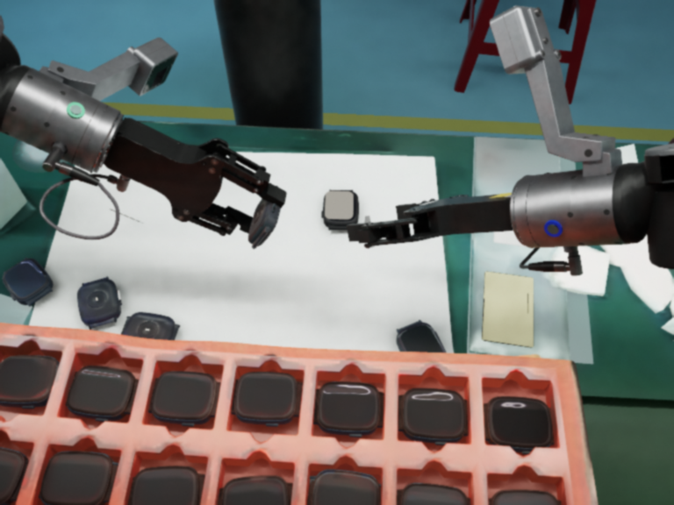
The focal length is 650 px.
As far as I can tell, the spot at pixel (x=495, y=425) is 0.504 metres from the camera.
The pale card located at (x=505, y=318) has a depth from the camera of 0.696 metres.
The z-distance from the camera to the spot at pixel (x=439, y=337) is 0.677 metres.
